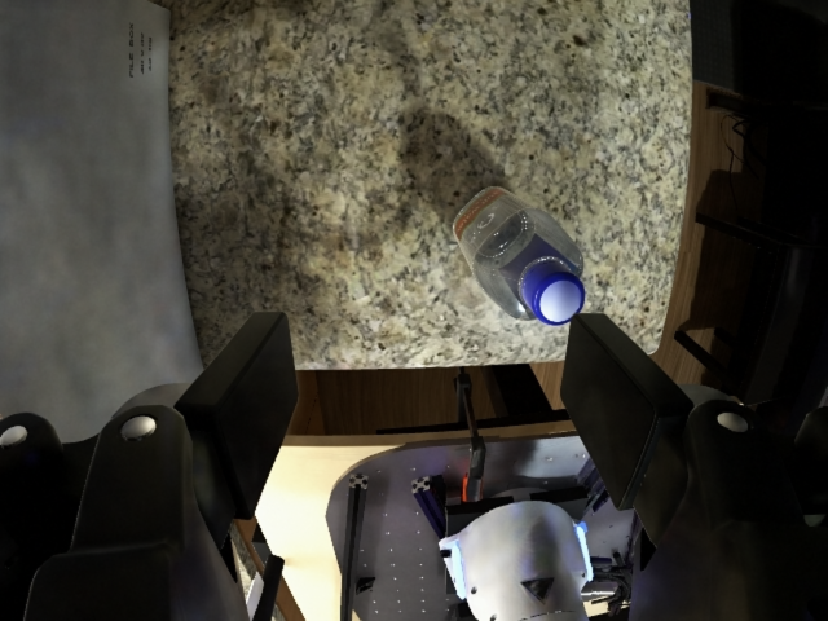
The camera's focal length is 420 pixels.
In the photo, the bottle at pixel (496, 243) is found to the right of the gripper.
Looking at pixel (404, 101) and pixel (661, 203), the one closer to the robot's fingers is pixel (404, 101).
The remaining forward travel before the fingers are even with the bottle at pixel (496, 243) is 6 in.
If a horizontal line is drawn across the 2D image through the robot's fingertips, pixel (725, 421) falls below it.
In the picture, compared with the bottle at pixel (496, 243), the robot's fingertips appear lower.
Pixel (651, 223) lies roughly 15 in from the fingertips.
